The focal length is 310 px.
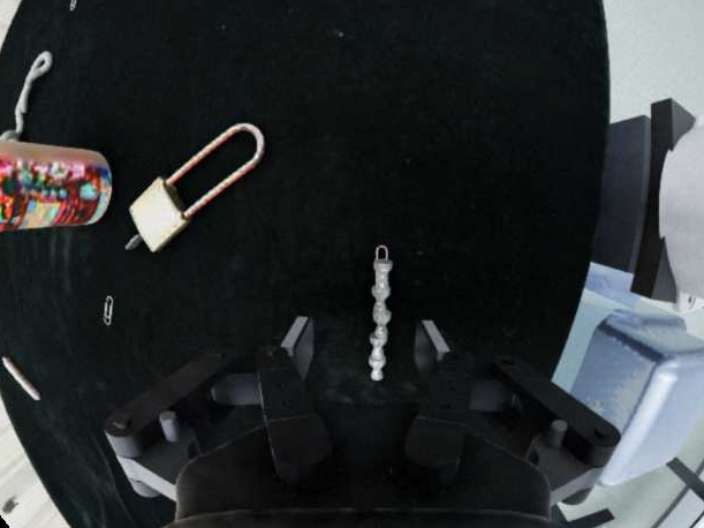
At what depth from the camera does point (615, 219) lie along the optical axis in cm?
20.7

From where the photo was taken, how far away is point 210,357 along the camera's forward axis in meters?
0.101

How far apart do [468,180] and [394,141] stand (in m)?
0.051

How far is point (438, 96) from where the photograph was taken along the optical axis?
0.169 meters

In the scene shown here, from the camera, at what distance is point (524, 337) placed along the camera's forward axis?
0.197 meters

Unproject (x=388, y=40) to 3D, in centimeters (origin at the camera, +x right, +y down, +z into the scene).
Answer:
(2.2, -14.1, 16.2)

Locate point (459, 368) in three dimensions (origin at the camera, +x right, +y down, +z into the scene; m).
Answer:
(0.036, 0.036, 0.100)

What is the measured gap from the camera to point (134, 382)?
0.217 m

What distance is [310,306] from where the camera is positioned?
0.643 feet

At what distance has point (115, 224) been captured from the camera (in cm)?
19.0

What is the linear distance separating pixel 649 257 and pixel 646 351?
16.8cm

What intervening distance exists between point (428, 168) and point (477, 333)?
4.47 inches

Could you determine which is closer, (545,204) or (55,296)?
(545,204)

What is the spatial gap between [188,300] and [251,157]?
0.107 meters

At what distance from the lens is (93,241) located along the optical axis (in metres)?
0.194

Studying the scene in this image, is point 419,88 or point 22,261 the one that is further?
point 22,261

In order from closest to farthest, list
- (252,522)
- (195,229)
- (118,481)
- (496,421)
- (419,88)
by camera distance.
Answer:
(252,522)
(496,421)
(419,88)
(195,229)
(118,481)
